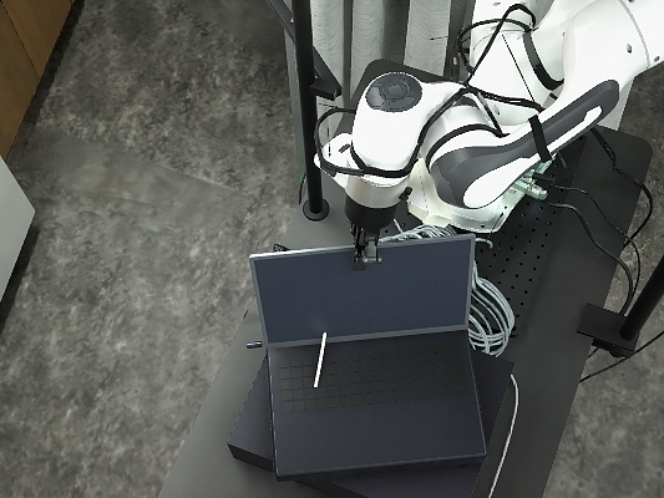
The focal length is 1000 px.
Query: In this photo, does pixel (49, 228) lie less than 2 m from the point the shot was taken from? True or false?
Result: false
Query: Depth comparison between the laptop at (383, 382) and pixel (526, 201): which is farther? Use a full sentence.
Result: In this photo, of the laptop at (383, 382) and pixel (526, 201), the more distant one is pixel (526, 201).
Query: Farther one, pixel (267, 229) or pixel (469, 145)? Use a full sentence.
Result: Of pixel (267, 229) and pixel (469, 145), the one with the larger depth is pixel (267, 229).
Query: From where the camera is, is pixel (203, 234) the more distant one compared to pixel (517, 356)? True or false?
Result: true
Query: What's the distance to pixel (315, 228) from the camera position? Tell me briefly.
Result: Pixel (315, 228) appears at a camera distance of 1.92 m.
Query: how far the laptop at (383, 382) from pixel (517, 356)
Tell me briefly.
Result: The laptop at (383, 382) and pixel (517, 356) are 0.29 m apart.
